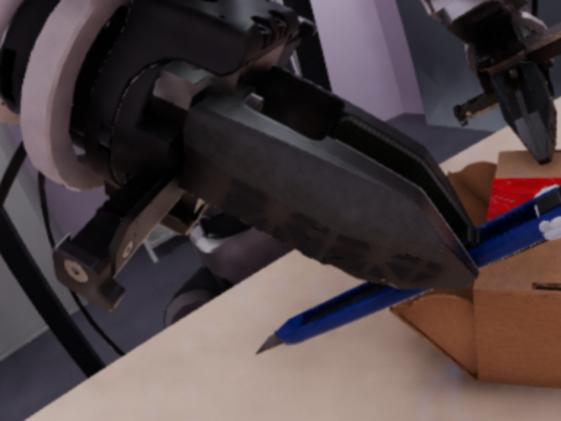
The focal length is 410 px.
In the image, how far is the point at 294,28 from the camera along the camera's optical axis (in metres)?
0.103

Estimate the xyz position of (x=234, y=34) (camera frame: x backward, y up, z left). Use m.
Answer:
(-0.077, 0.035, 0.009)

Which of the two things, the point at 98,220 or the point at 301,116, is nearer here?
the point at 98,220

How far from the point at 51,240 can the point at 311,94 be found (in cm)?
39.0

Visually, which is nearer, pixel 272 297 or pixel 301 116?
pixel 301 116

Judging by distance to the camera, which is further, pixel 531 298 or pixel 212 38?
pixel 531 298

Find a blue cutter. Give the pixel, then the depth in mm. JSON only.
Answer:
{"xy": [488, 246], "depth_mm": 97}

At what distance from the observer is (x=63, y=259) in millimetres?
74

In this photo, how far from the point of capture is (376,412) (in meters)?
0.172

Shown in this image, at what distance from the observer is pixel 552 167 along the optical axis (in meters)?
0.210

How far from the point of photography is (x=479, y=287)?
14.4 centimetres

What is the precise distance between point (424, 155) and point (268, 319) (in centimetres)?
19.1

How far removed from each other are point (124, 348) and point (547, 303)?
193.8 cm

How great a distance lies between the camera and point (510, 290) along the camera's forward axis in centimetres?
13.6

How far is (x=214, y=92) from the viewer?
0.089 m

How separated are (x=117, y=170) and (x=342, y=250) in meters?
0.056

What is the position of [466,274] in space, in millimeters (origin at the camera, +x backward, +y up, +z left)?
(-97, -15, -47)

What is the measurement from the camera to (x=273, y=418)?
0.622 ft
